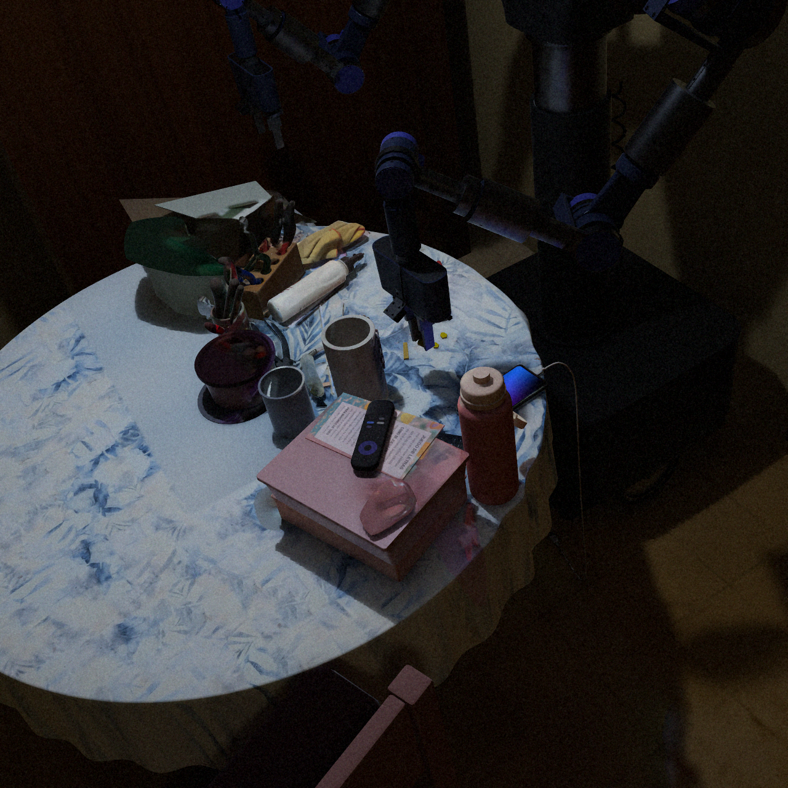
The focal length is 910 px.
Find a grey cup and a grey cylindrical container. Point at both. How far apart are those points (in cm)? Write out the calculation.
Grey cup: at (290, 399), depth ≈ 152.8 cm
Grey cylindrical container: at (359, 364), depth ≈ 153.1 cm
Gap in the image plane ≈ 13.0 cm
Depth gap = 153.1 - 152.8 = 0.3 cm
Distance = sqrt(gap in the image plane^2 + depth gap^2) = sqrt(13.0^2 + 0.3^2) = 13.0 cm
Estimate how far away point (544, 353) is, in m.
2.12
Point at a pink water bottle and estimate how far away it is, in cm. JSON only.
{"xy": [487, 475], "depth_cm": 136.8}
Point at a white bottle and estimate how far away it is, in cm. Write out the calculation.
Location: (281, 306)
Edge pixels: (271, 314), (344, 266)
Apparent size = sqrt((344 - 271)^2 + (314 - 266)^2) = 87 px
True size ≈ 18.3 cm
Distance from the camera = focal length * true size / apparent size = 910 * 18.3 / 87 = 191.4 cm
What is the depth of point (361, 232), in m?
1.97
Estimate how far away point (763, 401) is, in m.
2.37
